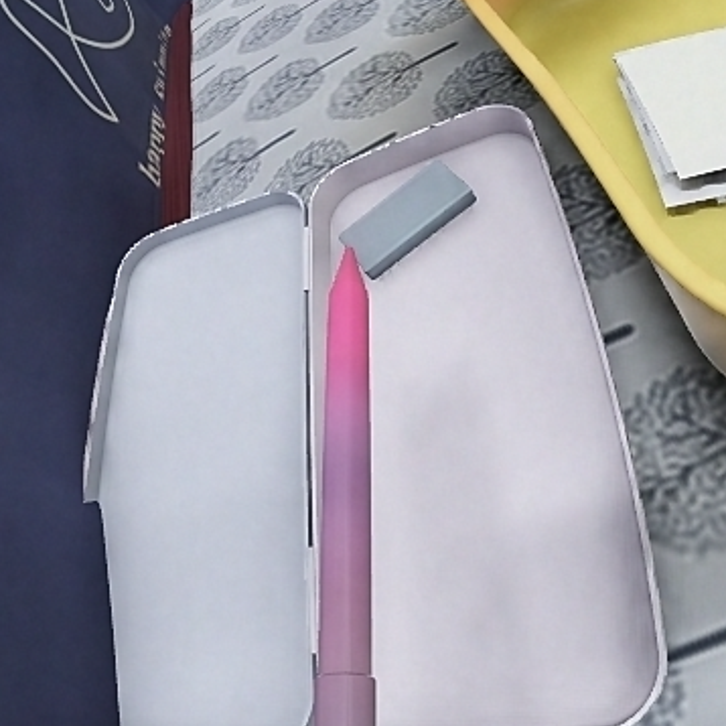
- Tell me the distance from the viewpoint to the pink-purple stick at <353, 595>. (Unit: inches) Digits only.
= 3.6
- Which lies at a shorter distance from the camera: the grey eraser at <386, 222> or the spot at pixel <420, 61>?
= grey eraser at <386, 222>
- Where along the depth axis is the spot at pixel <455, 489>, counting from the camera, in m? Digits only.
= 0.176
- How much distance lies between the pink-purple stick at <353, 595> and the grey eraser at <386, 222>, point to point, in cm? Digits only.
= 16.1
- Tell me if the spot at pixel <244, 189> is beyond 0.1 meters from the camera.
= yes
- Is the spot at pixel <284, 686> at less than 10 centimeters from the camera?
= no
